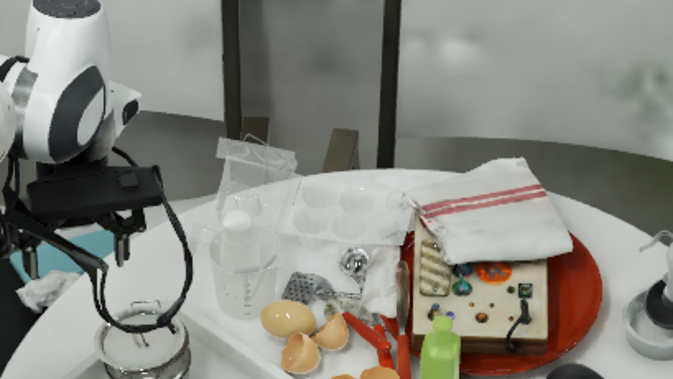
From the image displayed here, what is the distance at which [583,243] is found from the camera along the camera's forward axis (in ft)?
16.054

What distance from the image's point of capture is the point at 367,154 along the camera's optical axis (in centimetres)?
566.6

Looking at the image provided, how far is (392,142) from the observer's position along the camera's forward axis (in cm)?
537.8

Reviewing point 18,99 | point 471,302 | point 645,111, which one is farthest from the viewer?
point 645,111

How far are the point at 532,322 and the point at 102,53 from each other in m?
0.707

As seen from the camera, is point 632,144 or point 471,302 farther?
point 632,144

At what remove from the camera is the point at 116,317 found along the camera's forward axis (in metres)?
4.696

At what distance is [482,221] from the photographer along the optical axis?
4.803 metres

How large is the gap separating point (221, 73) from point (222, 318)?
2.036ft

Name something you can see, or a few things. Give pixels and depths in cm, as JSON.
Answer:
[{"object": "white towel", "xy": [504, 206], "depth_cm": 483.9}, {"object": "eggshell", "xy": [333, 338], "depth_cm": 475.8}, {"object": "steamer insert", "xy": [170, 373], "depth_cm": 465.1}, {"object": "chair", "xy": [593, 58], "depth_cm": 528.4}]

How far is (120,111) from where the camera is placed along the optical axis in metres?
4.375

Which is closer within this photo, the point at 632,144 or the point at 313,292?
the point at 313,292

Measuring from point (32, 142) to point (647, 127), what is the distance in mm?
1305

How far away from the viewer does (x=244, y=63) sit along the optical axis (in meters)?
5.555

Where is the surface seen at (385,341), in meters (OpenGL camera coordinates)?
(0.055, -0.169, -4.747)

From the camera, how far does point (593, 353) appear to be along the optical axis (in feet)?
15.668

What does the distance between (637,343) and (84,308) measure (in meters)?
0.626

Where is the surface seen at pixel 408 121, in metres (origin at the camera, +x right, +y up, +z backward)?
(0.091, 0.086, -5.365)
